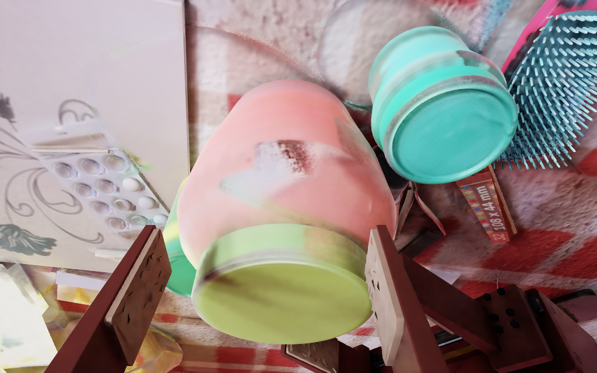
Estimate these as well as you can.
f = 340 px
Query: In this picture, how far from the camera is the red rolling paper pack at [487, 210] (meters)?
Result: approx. 0.300 meters
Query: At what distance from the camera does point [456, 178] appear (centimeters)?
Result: approx. 18.8 centimeters
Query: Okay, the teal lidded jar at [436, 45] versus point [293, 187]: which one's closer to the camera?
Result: point [293, 187]
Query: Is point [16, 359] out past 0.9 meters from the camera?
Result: no
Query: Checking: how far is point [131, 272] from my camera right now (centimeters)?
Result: approx. 10.6 centimeters
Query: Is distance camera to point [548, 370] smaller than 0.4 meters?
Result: yes
